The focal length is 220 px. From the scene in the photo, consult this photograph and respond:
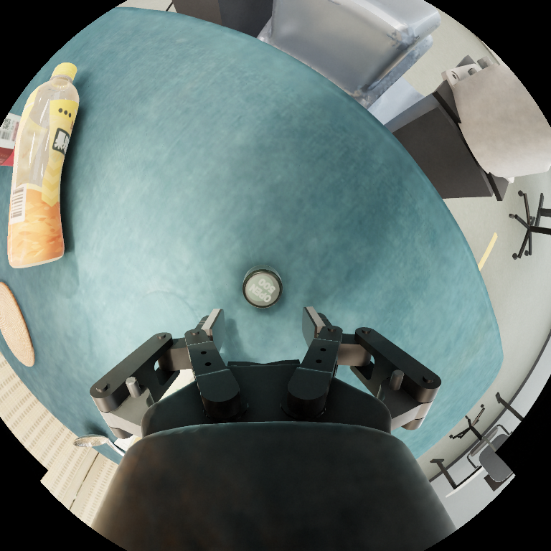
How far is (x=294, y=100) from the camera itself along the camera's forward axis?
13.8cm

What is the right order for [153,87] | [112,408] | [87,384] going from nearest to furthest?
[112,408], [153,87], [87,384]

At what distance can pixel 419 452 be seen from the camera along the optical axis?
29.0cm

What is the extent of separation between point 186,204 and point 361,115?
6.69 inches

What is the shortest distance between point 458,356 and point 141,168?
1.439ft

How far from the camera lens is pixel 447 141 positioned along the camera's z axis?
0.570ft

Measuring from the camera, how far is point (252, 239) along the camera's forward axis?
0.163 meters

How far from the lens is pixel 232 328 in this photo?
17.9cm

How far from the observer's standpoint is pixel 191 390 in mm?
65

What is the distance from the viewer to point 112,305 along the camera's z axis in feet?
0.544

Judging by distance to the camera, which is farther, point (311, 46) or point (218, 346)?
point (311, 46)

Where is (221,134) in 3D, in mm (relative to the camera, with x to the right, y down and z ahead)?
(-43, -111, 141)

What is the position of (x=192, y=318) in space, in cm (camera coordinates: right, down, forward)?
(-7.2, 3.7, 17.4)

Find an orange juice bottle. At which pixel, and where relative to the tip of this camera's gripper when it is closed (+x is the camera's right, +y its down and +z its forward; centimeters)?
(37, 227), offset (-19.3, -7.5, -5.6)

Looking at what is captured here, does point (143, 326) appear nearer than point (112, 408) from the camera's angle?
No

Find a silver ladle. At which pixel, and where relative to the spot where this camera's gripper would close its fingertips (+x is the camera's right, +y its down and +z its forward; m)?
[103, 439], offset (-0.295, 0.256, 0.059)

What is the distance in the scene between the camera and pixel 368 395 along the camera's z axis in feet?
0.203

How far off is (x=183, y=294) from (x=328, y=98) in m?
0.211

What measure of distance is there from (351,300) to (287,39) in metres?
0.407
